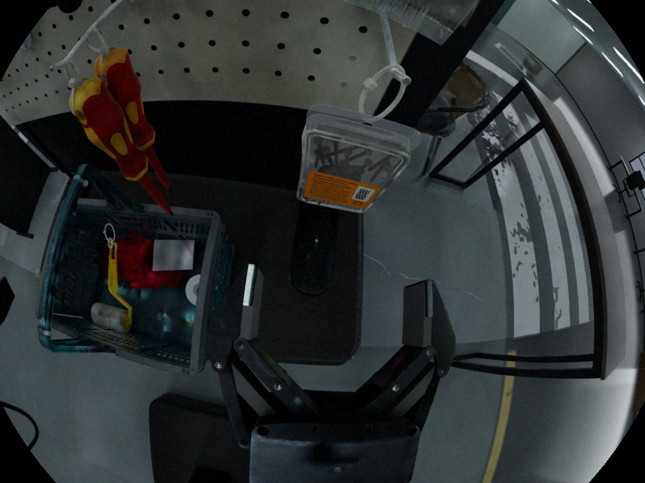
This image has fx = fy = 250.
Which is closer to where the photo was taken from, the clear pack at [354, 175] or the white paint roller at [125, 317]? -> the clear pack
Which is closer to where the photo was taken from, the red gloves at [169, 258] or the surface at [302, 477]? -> the surface at [302, 477]
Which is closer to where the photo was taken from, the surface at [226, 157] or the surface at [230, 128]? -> the surface at [230, 128]
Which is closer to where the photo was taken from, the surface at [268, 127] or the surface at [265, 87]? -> the surface at [265, 87]
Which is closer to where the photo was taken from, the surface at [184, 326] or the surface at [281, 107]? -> the surface at [281, 107]
